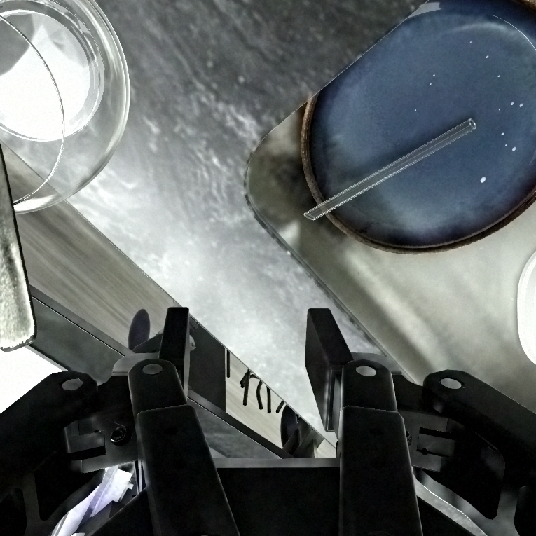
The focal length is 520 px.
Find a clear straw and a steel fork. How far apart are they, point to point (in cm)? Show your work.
Clear straw: at (344, 198), depth ~ 44.3 cm
Steel fork: at (8, 303), depth ~ 20.9 cm
Difference across the image ~ 20.3 cm
Depth difference = 44.3 - 20.9 = 23.4 cm
Distance = sqrt(difference across the image**2 + depth difference**2) = sqrt(20.3**2 + 23.4**2) = 31.0 cm
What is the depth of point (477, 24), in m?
0.400
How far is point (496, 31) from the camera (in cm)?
40.2
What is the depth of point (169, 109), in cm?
30.7
